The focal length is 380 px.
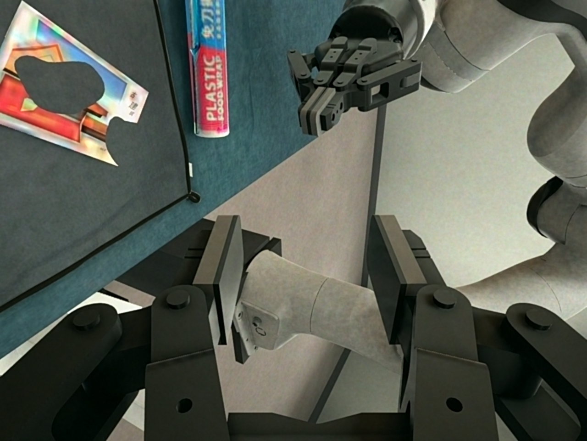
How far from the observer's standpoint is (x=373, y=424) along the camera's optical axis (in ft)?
0.212

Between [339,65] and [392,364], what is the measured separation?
50.9 cm

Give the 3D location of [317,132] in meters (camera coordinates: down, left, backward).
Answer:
(-0.068, -0.018, -0.291)

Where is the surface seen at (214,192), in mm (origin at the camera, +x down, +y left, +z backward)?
(-43, 121, -583)

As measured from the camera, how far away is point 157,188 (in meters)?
0.469

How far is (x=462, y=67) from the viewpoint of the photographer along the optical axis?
1.409 feet

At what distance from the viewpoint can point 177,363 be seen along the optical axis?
0.067 m

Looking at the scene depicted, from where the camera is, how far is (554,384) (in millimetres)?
73

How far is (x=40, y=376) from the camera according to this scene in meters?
0.070

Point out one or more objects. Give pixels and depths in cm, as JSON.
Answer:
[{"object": "picture card", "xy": [27, 117], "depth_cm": 31.9}, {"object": "plastic food wrap roll", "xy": [213, 29], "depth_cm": 44.3}]

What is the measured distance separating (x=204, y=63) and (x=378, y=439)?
46.8cm

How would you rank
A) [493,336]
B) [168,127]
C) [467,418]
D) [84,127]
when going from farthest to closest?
[168,127], [84,127], [493,336], [467,418]

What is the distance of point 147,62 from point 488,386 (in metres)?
0.445

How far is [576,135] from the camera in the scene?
1.589 ft

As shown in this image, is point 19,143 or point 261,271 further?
point 261,271

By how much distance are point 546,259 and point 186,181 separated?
579mm

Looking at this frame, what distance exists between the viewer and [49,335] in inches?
3.10

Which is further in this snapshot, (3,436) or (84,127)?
(84,127)
